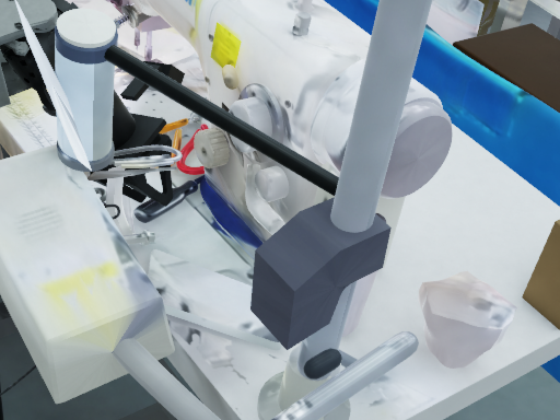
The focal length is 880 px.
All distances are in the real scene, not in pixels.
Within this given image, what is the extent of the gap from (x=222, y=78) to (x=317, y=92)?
5.80 inches

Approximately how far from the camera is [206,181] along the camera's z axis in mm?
1031

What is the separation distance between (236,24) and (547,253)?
39.8 centimetres

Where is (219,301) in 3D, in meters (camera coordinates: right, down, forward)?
(-0.060, 0.091, 0.881)

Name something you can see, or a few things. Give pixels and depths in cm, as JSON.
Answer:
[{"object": "dark blue curved band", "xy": [216, 201], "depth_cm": 100.5}, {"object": "black handled screwdriver", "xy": [147, 209], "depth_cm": 96.5}]

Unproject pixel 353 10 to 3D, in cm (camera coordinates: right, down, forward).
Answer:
(13.7, -36.6, 164.9)

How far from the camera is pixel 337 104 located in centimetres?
81.4

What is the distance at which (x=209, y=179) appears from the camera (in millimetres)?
1013

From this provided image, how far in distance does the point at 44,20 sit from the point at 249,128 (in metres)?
0.248

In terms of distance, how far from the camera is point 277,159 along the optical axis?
66.2cm

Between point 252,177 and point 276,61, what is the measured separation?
0.124 m

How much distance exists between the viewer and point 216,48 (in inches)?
36.33

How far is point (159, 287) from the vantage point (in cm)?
88.5

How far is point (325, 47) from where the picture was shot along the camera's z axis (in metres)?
0.848

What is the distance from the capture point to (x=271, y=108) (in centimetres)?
86.2
